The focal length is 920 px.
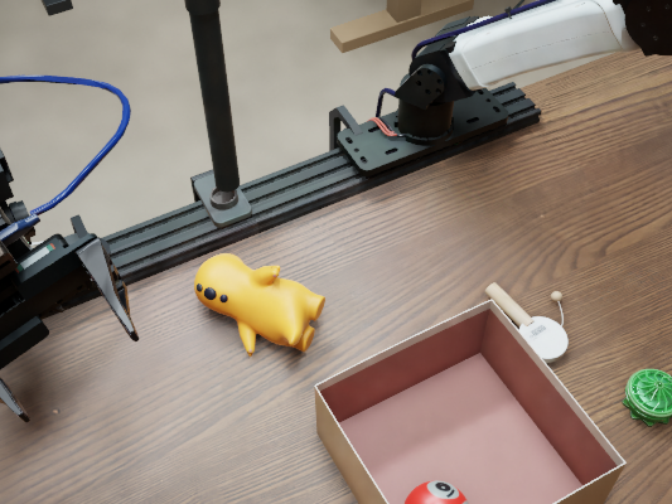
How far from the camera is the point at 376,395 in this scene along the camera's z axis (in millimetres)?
875

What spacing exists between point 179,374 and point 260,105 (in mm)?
1435

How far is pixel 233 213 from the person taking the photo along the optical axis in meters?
1.008

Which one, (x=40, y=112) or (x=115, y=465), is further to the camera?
(x=40, y=112)

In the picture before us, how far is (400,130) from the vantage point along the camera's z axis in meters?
1.066

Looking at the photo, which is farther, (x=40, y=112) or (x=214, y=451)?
(x=40, y=112)

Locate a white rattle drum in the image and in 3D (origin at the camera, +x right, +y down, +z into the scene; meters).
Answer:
[551, 344], at (0.215, 0.092, 0.922)

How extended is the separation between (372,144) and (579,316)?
30.1 centimetres

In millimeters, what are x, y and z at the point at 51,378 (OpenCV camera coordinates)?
(-284, 126, 910)

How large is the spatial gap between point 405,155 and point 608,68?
0.335m

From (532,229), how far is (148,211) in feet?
3.963

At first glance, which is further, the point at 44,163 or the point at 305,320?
the point at 44,163

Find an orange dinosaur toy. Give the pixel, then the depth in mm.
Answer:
(242, 295), 909 mm

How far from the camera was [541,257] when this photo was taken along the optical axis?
1.003m

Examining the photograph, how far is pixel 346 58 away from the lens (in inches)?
93.30

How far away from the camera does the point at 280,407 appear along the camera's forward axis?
2.919 feet

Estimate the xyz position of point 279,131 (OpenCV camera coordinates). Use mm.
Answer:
(-136, -289, 2205)

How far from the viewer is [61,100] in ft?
7.470

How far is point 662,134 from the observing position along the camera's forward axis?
1120 mm
